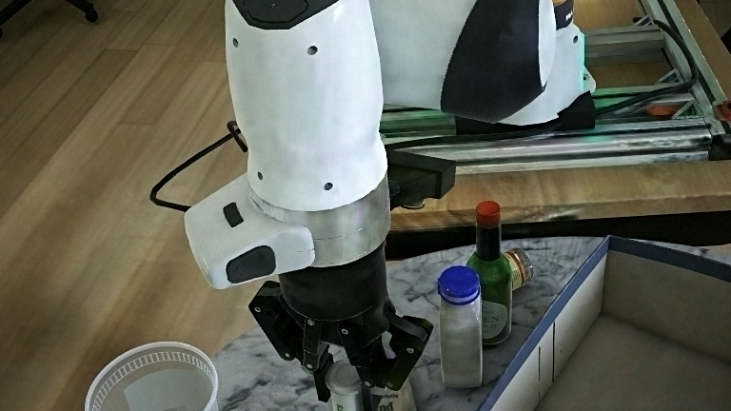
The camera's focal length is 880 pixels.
between the point at (692,383) and the point at (535,196) which is further from camera

the point at (535,196)

Does the point at (190,170) fall at a range of less than 590 centimetres from the camera? Write 1 for yes and 0 for no.

1

Quick check: how far is the white bottle seen at (452,339) from the point at (673,57)?

~57.9 centimetres

